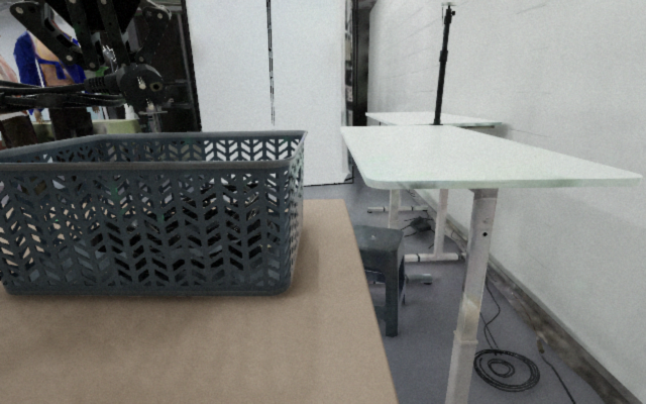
camera to the desk near (410, 168) distance pls
Answer in meters. No need to be exact. 0.8
Can you measure the grey plastic basket near (97, 277) to the surface at (611, 127) (meters)? No need to be exact. 1.7
So how far away from us is the grey plastic basket near (97, 277) in this picture (meters)? No need to be exact. 0.3
the surface at (611, 127) further from lens than the surface at (570, 206) No
